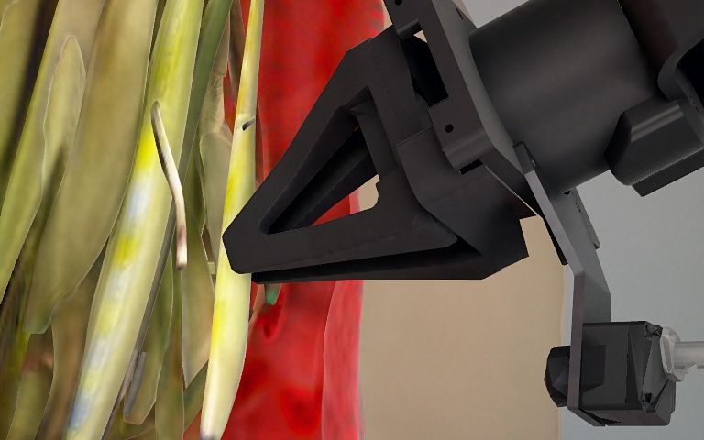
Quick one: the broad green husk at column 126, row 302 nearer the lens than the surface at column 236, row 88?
yes
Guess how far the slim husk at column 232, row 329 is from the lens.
52.0 centimeters
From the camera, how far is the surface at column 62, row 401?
49.7 centimeters
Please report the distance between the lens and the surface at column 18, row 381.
52.1 centimeters
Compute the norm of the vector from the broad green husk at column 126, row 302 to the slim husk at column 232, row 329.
3.5 centimeters
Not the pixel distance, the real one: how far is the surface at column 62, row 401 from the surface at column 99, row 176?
6.9 centimeters
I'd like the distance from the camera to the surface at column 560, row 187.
49.7 centimeters
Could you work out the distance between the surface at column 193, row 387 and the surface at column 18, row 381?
6.9 centimeters
